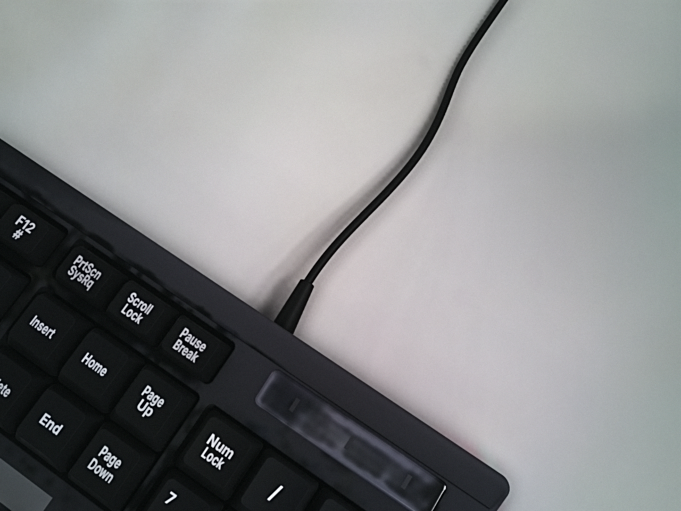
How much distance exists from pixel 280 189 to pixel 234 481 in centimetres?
9.7

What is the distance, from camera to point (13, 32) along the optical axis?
224 mm

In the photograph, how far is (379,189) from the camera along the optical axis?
21.0 centimetres

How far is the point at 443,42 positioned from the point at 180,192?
4.42 inches

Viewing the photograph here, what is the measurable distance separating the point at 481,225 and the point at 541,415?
6.5 centimetres

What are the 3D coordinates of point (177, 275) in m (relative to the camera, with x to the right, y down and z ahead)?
(-0.048, 0.006, 0.176)

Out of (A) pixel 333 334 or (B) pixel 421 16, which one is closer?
(A) pixel 333 334

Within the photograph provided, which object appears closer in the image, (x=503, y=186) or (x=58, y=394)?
(x=58, y=394)

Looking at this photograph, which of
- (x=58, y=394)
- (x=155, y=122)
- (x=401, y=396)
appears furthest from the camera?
(x=155, y=122)

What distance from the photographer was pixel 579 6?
23.1 centimetres

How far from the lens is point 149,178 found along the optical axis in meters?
0.21

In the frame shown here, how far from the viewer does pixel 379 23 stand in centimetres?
22.8

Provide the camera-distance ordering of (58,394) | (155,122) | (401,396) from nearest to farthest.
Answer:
(58,394)
(401,396)
(155,122)

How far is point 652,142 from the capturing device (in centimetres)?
21.6

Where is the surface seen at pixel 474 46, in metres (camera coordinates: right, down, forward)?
(0.049, -0.077, 0.221)

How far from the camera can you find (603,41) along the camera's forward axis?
22.7 cm

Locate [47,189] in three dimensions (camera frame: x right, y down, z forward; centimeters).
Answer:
(-8.9, -2.0, 18.3)

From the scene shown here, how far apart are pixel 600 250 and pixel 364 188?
84 mm

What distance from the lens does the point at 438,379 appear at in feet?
0.64

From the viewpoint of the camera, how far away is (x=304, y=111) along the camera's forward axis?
21.8 cm

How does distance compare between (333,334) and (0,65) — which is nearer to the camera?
(333,334)
